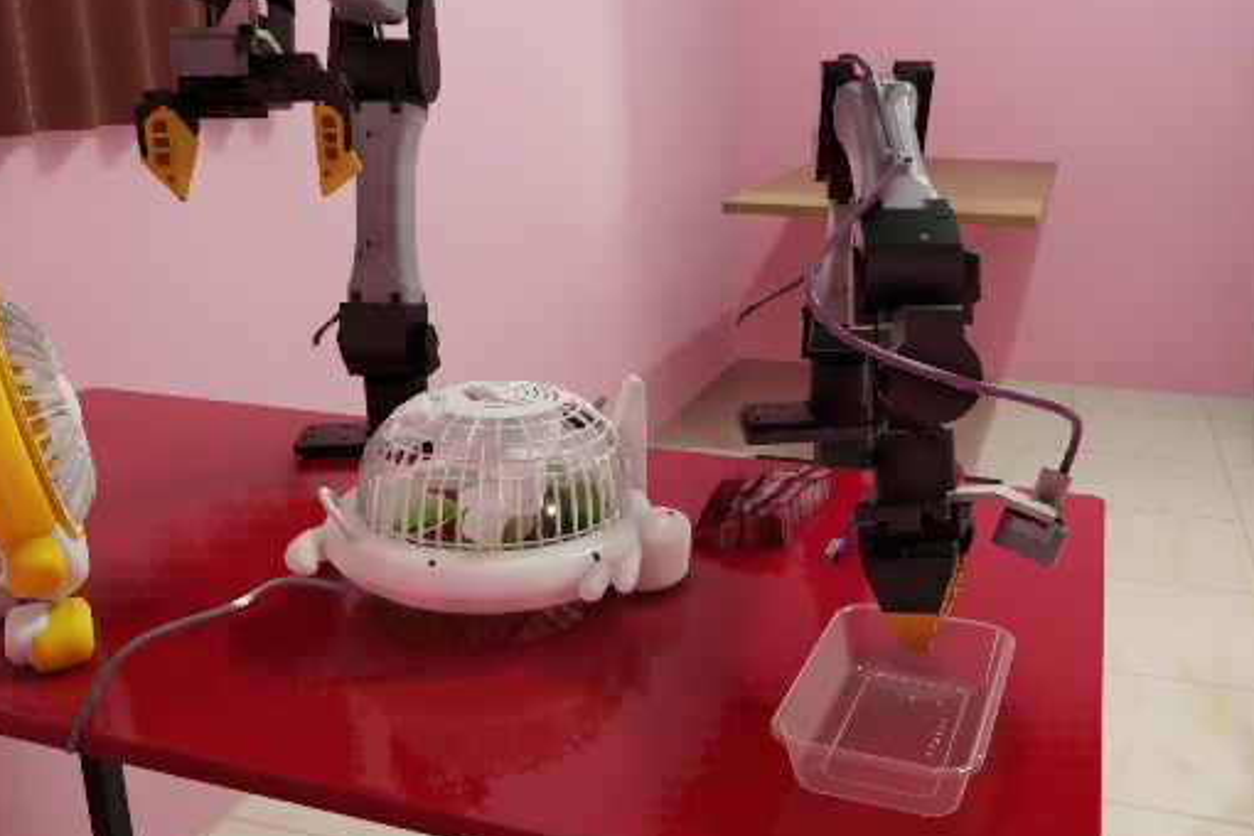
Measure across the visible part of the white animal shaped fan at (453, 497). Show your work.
True size ≈ 24.7 cm
Edge pixels: (322, 502), (646, 491)
Size in pixels = √((646 - 322)² + (502 - 491)²) = 324 px
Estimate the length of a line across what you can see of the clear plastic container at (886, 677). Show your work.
True size ≈ 12.0 cm
Edge pixels: (793, 683), (992, 728)
Size in pixels = √((992 - 793)² + (728 - 683)²) = 204 px
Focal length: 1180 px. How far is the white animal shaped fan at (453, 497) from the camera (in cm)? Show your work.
Distance = focal length × true size / size in pixels = 1180 × 24.7 / 324 = 90.0 cm
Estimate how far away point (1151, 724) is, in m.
1.998
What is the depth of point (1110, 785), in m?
1.836
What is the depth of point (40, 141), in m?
1.370
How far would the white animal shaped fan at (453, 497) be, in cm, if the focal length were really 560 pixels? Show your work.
Distance = focal length × true size / size in pixels = 560 × 24.7 / 324 = 42.7 cm
